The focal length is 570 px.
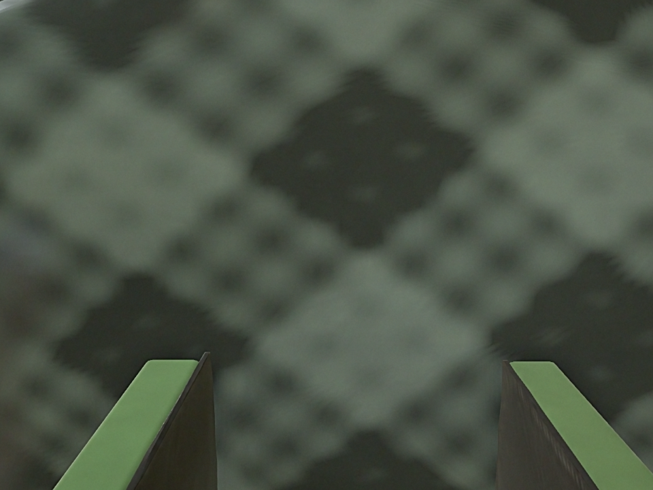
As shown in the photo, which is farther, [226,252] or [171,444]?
[226,252]

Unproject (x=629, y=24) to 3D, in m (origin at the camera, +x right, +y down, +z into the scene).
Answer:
(0.042, -0.031, 0.078)

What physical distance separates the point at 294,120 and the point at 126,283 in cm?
3.4

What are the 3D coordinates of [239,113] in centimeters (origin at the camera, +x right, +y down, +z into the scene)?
(-1.1, -1.7, 7.5)

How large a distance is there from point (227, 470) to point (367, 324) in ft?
0.111

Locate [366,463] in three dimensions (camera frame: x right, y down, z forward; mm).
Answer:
(6, 34, 87)

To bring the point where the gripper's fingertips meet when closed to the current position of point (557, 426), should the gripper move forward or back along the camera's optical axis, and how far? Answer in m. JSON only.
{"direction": "back", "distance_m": 0.022}

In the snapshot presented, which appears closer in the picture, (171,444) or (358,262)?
(171,444)

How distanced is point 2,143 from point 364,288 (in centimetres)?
5.3

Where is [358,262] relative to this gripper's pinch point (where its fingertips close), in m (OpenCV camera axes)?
(0.000, -0.023, 0.001)

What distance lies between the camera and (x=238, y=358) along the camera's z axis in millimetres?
85

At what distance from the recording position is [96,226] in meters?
0.079

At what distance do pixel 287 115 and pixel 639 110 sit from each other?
49mm

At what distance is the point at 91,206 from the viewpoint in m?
0.078

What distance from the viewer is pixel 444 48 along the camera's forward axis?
77 millimetres

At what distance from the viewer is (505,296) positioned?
81 millimetres

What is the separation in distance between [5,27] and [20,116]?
0.011 metres

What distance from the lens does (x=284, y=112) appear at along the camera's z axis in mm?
76

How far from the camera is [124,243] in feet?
0.263

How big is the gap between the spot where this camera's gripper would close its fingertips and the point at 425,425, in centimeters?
1.2

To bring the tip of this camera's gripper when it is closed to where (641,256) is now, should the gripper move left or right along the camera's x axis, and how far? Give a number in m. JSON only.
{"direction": "right", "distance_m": 0.041}

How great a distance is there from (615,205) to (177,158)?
0.061m

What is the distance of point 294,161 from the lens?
0.253 feet

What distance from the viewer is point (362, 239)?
80 millimetres

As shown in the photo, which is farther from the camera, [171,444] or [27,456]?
[27,456]
